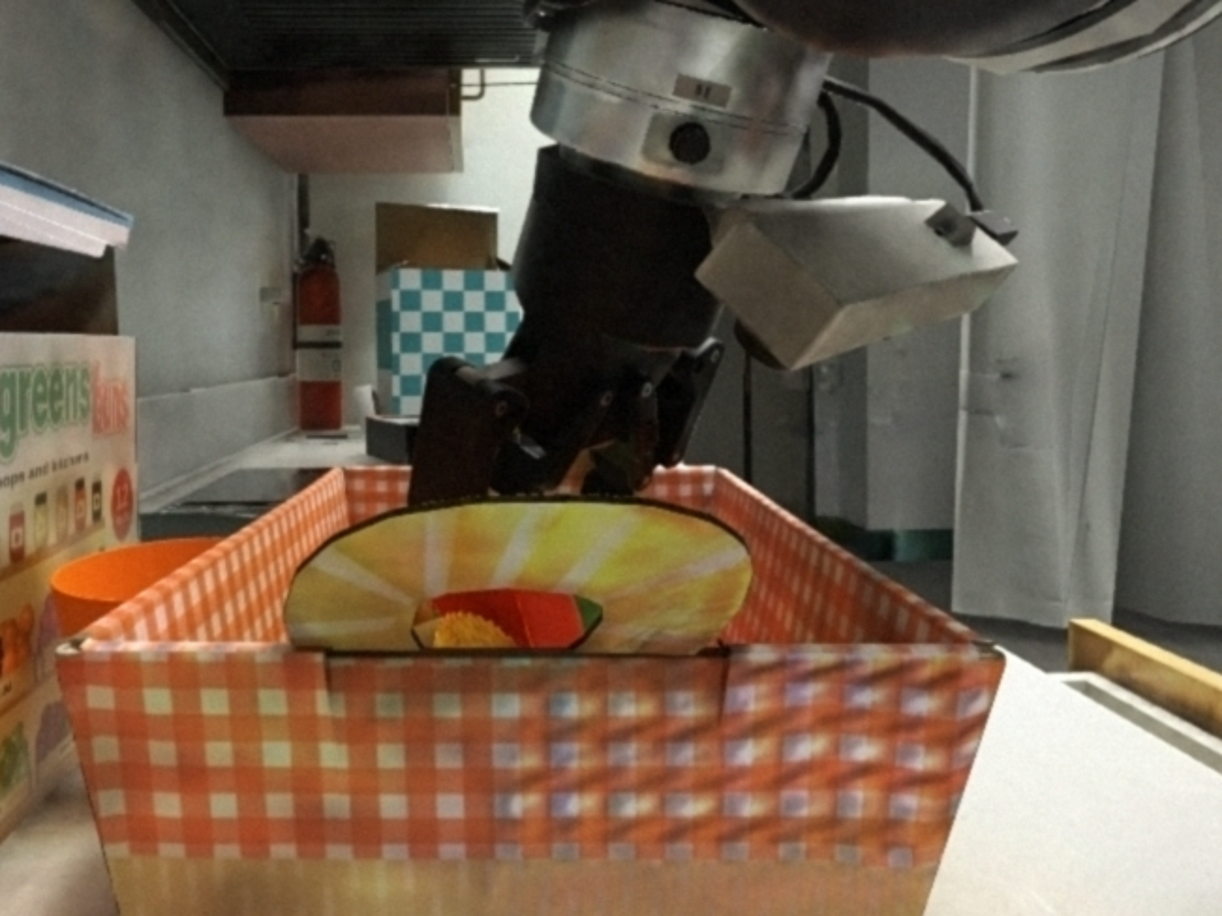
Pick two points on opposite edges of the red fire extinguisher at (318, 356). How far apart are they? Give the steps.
Actual size ~ 37.0 cm
Edge pixels: (318, 233), (318, 429)
Size in pixels = 429 - 233 = 196 px
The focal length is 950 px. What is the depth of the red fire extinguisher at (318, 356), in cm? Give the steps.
Distance from the camera = focal length * actual size / size in pixels = 950 * 37.0 / 196 = 179.3 cm
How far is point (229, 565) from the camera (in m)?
0.262
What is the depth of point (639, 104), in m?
0.270
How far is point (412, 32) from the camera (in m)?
1.225
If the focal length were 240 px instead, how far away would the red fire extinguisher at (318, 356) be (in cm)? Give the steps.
Distance from the camera = focal length * actual size / size in pixels = 240 * 37.0 / 196 = 45.3 cm
